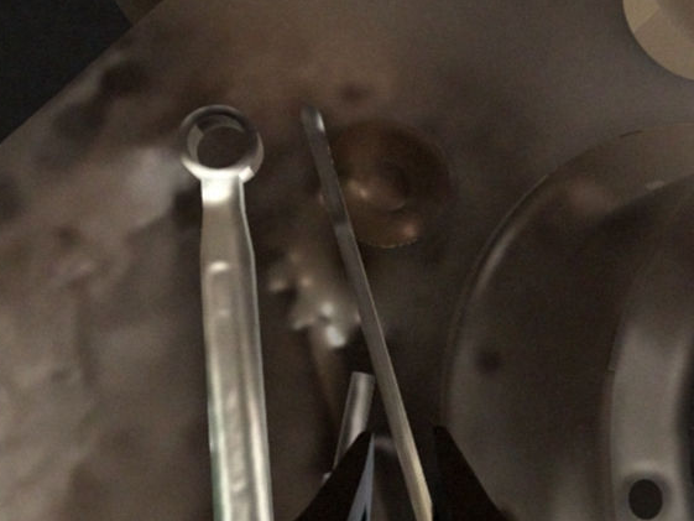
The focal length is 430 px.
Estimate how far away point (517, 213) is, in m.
0.151
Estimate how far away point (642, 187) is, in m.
0.159
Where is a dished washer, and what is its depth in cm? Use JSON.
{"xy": [426, 198], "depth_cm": 16.6}
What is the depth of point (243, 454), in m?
0.135
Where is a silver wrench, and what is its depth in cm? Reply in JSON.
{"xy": [228, 269], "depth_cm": 14.3}
